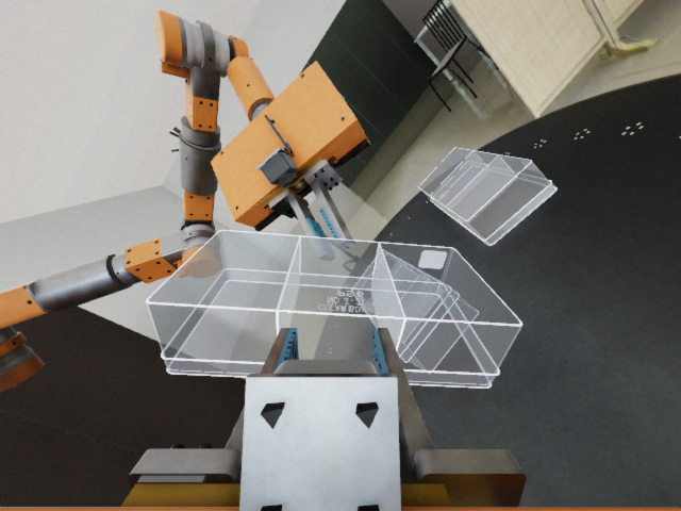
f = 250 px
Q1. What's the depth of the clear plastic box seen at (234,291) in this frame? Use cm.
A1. about 14.2 centimetres

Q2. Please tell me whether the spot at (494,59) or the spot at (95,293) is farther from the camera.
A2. the spot at (494,59)

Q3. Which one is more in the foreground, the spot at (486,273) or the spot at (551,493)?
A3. the spot at (551,493)

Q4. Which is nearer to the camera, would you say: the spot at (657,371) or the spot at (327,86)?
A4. the spot at (657,371)

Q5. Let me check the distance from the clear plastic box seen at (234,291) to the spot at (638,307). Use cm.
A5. about 29.1 centimetres

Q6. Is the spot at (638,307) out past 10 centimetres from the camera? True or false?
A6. true

